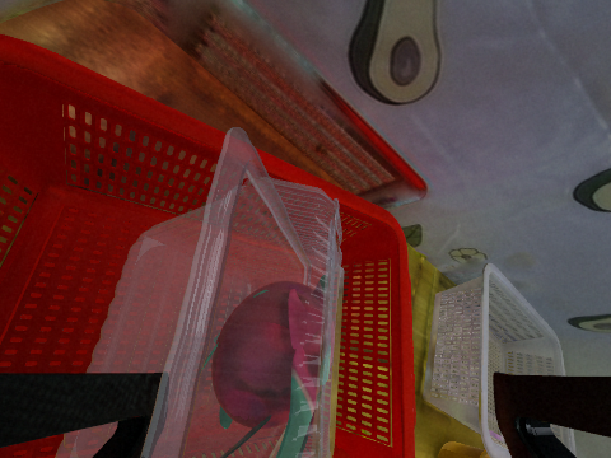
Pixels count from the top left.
In this image, the depth of the white plastic basket near (471, 400) is roughly three hundred ten millimetres.
Comparing how far the clear plastic box near (275, 312) and the red plastic basket near (47, 307) are from the camera, the nearer is the clear plastic box.
Looking through the camera, pixel (41, 163) is about one hundred eighty-six millimetres away.
